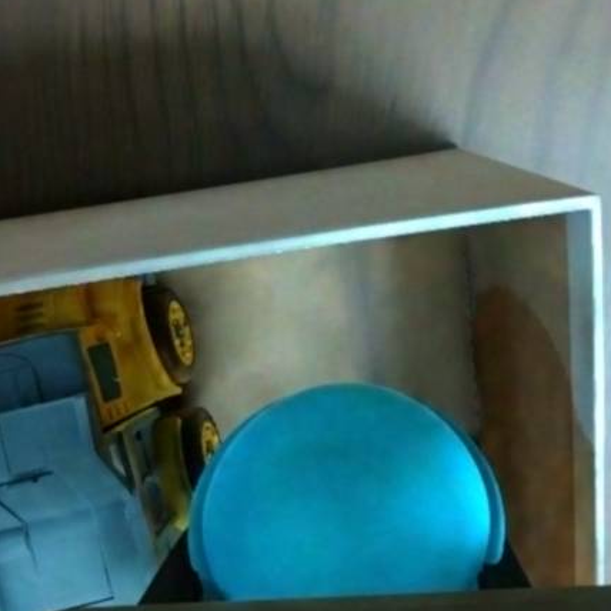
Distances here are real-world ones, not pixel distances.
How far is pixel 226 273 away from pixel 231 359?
33mm

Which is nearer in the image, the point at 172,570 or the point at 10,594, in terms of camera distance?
the point at 172,570

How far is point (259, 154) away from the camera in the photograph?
20.4 cm

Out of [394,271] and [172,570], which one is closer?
[172,570]

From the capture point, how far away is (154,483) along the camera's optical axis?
0.172m

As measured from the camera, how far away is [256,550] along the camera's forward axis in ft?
0.287

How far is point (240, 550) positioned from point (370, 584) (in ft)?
0.065

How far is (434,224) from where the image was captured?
0.359ft

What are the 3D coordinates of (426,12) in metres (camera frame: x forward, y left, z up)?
(0.190, -0.039, 0.094)

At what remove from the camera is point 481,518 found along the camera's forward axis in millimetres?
94

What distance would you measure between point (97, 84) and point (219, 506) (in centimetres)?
15.1

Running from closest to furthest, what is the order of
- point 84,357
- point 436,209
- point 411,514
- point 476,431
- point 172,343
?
point 411,514
point 436,209
point 84,357
point 172,343
point 476,431

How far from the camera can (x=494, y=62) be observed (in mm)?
195

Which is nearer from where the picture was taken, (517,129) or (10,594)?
(10,594)

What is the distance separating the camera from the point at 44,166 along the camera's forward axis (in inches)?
8.03

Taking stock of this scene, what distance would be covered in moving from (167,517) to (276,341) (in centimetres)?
7.2

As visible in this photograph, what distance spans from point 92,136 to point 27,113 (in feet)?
0.065

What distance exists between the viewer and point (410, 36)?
192mm

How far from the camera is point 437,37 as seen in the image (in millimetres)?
192

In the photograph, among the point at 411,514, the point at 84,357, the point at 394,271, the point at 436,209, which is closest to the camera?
the point at 411,514

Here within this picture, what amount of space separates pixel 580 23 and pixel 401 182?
0.099m

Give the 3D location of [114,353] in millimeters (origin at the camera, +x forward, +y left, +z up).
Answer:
(174, 53, -13)

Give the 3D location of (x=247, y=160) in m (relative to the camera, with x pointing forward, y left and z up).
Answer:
(0.204, 0.019, 0.049)
